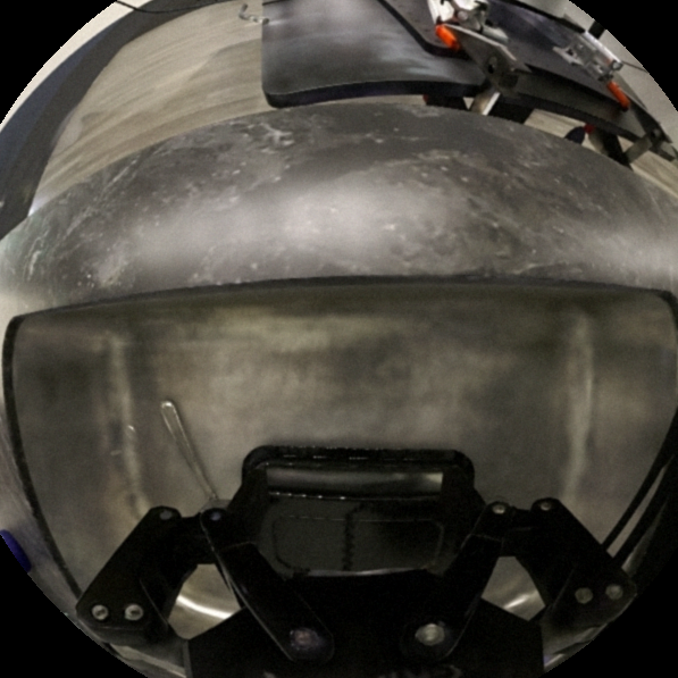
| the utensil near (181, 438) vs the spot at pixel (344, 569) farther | the utensil near (181, 438) |
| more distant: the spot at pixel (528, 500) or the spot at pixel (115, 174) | the spot at pixel (528, 500) |
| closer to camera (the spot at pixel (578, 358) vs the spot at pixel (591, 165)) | the spot at pixel (591, 165) |
